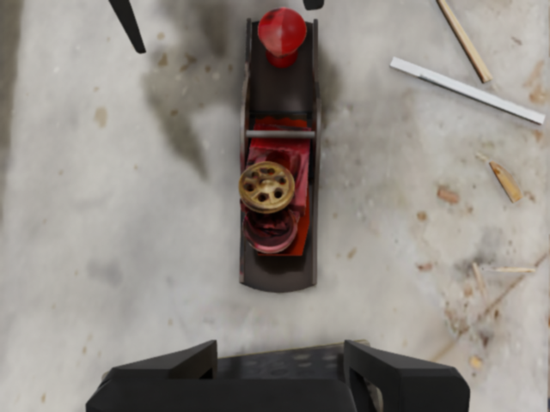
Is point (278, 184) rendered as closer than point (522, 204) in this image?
Yes

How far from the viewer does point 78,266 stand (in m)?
0.276

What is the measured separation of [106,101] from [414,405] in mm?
266

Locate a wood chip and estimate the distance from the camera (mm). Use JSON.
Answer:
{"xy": [508, 188], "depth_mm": 279}

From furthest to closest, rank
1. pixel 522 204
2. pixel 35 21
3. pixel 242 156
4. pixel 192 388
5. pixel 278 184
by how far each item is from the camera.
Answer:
1. pixel 35 21
2. pixel 522 204
3. pixel 242 156
4. pixel 278 184
5. pixel 192 388

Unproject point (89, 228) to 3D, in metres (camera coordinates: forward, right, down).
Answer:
(0.279, -0.122, 0.015)

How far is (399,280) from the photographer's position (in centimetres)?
27.3

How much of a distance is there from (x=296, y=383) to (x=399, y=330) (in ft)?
0.560

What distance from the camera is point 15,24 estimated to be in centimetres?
30.2

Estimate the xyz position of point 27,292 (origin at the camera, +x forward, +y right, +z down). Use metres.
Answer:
(0.273, -0.160, 0.056)

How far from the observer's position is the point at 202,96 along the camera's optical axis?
29.3 centimetres

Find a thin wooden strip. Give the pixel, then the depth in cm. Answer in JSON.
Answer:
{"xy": [470, 53], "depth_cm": 29.3}

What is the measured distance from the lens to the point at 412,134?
288 millimetres

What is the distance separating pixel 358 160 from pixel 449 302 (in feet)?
0.357

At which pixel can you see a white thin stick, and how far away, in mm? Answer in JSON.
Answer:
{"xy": [459, 86], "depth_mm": 289}

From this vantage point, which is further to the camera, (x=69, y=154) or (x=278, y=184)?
(x=69, y=154)

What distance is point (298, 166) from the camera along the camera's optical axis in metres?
0.250

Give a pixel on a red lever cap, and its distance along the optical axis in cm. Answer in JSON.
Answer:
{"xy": [279, 204], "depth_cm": 21.6}

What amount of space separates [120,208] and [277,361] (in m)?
0.142

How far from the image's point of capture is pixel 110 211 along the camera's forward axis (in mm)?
281

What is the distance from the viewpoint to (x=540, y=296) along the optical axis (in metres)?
0.271
